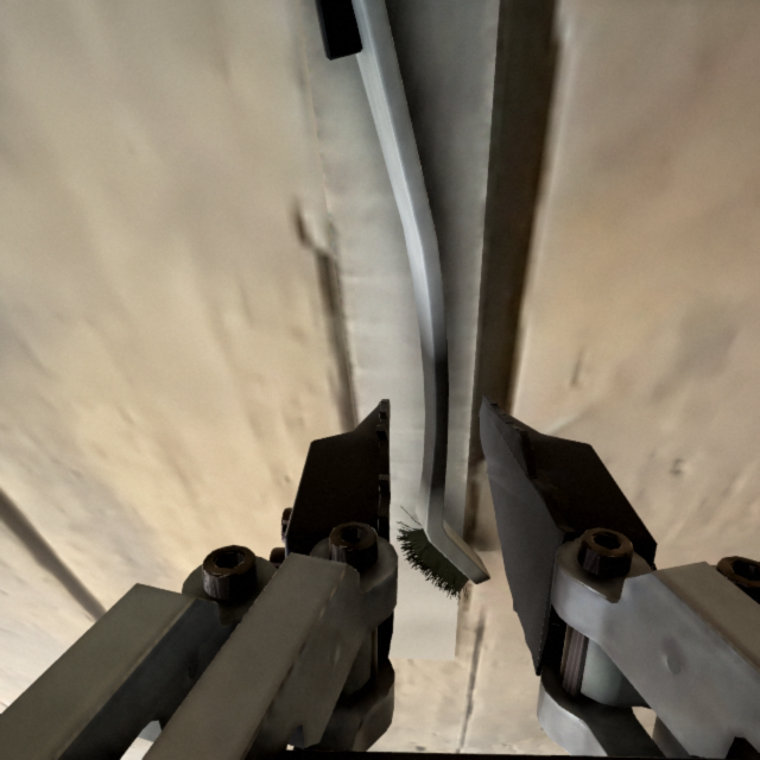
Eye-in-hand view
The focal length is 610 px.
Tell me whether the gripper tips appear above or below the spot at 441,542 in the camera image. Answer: above
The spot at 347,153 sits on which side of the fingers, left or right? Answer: left
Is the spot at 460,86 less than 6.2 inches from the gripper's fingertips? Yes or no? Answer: yes
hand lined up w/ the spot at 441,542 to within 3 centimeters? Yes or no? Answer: no
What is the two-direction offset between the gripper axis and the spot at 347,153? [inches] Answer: left 0.7 inches; up 2.0 inches
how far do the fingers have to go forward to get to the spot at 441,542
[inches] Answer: 2.0 inches
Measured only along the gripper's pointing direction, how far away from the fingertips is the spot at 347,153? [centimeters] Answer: 1.3 centimeters
